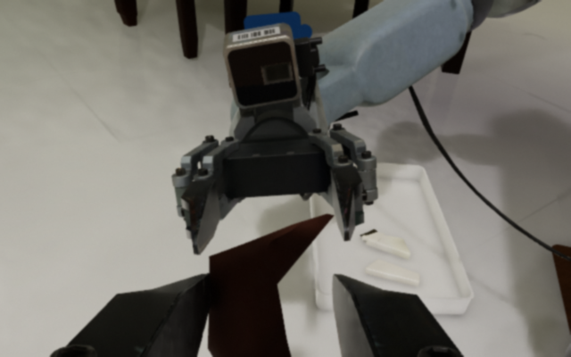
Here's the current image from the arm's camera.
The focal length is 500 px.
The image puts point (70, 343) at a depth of 0.070 meters.
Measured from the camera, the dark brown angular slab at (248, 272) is 0.119 meters away.
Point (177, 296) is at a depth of 0.088 meters.
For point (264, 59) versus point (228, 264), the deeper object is point (264, 59).
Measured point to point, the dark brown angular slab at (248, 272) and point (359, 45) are 0.387 meters apart.
